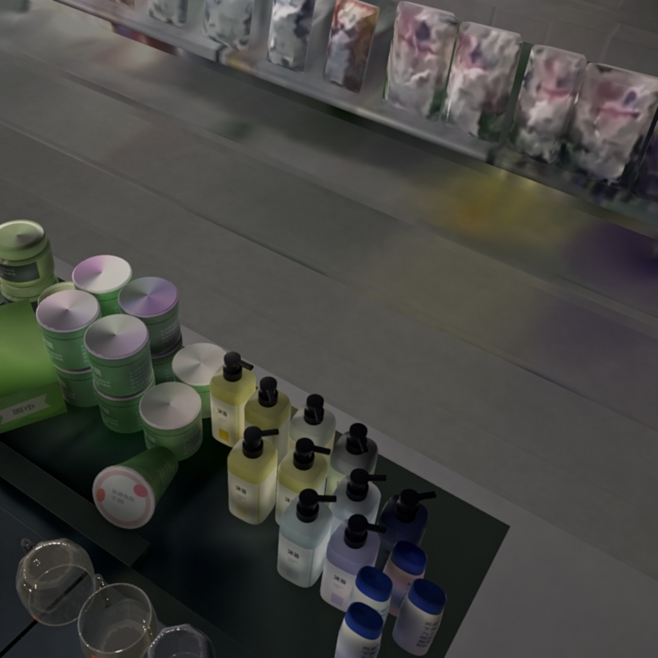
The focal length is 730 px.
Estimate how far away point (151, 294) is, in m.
1.168
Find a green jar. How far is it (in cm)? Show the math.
Location: (171, 408)
Endpoints: (142, 422), (201, 420)
Apparent size = sqrt((201 - 142)**2 + (422 - 420)**2) = 59 px
True size ~ 9.2 cm
Depth = focal length * true size / apparent size = 730 * 9.2 / 59 = 113.8 cm
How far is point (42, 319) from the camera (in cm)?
110.9
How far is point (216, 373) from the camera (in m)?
1.124
